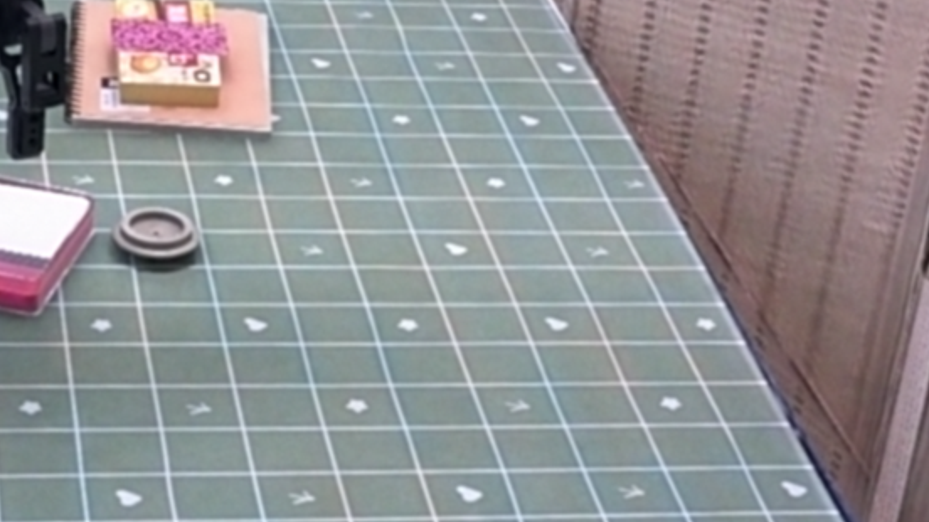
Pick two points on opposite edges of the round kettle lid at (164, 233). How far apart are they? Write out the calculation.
Physical span ≈ 6.0 cm
Opposite edges: (111, 233), (199, 233)
Apparent span = 199 − 111 = 88 px
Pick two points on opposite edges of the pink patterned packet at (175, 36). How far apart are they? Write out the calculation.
Physical span ≈ 8.8 cm
Opposite edges: (111, 34), (226, 39)
Apparent span = √((226 − 111)² + (39 − 34)²) = 115 px
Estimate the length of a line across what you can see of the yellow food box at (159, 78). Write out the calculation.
Physical span ≈ 7.6 cm
Opposite edges: (118, 77), (220, 81)
Apparent span = √((220 − 118)² + (81 − 77)²) = 102 px
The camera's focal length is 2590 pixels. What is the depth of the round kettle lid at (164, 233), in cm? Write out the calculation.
Distance = focal length × physical span ÷ apparent span = 2590 × 6.0 ÷ 88 = 176.6 cm
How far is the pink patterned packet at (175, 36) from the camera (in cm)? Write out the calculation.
Distance = focal length × physical span ÷ apparent span = 2590 × 8.8 ÷ 115 = 198.2 cm
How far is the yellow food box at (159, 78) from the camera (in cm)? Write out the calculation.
Distance = focal length × physical span ÷ apparent span = 2590 × 7.6 ÷ 102 = 193.0 cm
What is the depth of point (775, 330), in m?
2.06
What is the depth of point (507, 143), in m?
1.94
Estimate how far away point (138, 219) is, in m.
1.75
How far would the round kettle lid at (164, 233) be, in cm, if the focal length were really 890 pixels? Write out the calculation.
Distance = focal length × physical span ÷ apparent span = 890 × 6.0 ÷ 88 = 60.7 cm
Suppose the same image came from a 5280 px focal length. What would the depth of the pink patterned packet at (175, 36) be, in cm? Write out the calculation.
Distance = focal length × physical span ÷ apparent span = 5280 × 8.8 ÷ 115 = 404.0 cm
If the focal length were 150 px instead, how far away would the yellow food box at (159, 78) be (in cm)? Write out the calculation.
Distance = focal length × physical span ÷ apparent span = 150 × 7.6 ÷ 102 = 11.2 cm
